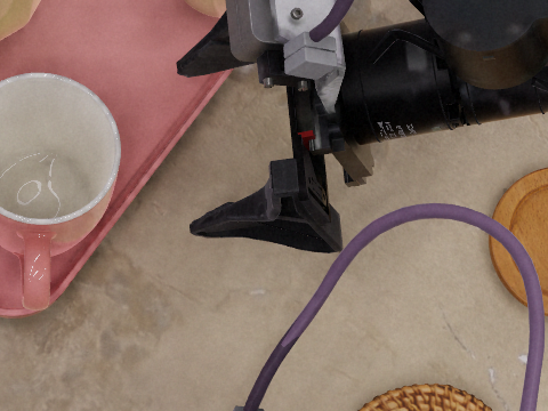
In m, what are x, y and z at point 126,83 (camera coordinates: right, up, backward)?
(-0.085, 0.070, -1.135)

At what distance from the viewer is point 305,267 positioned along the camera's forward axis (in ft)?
3.684

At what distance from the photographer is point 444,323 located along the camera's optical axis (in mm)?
1124

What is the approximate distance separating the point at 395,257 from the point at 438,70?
200 mm

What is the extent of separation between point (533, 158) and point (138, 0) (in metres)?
0.249

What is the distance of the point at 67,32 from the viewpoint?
1.140 meters

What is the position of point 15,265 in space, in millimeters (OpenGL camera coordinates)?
(-144, -33, -1096)

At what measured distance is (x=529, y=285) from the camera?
2.635ft

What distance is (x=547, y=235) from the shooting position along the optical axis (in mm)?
1141

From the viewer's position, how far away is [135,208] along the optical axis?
112.0 cm

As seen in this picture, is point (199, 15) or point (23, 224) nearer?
point (23, 224)

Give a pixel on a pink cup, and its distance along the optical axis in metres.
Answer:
(14,174), 1.102 metres

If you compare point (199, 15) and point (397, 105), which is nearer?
point (397, 105)

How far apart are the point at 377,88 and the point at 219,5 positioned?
0.602 feet

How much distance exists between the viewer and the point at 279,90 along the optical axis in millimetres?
1152

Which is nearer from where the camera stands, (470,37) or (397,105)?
(470,37)

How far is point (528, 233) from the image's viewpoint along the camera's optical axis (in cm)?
114.0

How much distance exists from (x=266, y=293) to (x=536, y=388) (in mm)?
359
